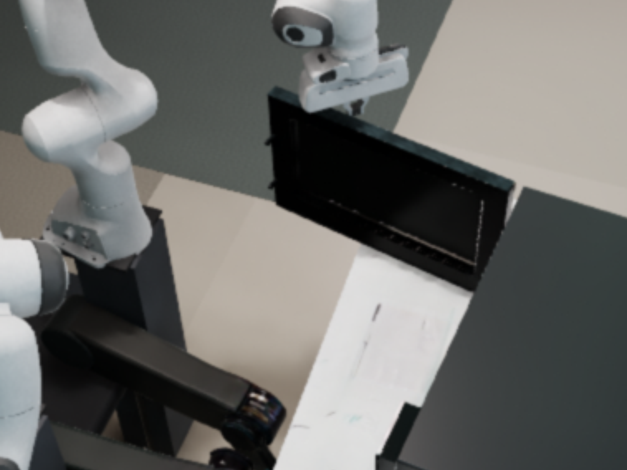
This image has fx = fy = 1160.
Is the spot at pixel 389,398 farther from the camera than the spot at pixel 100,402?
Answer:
No.
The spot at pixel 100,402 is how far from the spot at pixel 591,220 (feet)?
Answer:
About 3.7ft.
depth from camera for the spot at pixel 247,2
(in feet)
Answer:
About 13.2ft.
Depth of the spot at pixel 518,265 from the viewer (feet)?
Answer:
About 6.2ft.
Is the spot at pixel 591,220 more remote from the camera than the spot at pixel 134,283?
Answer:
No.
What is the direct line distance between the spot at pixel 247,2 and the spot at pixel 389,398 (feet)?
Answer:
About 7.4ft.
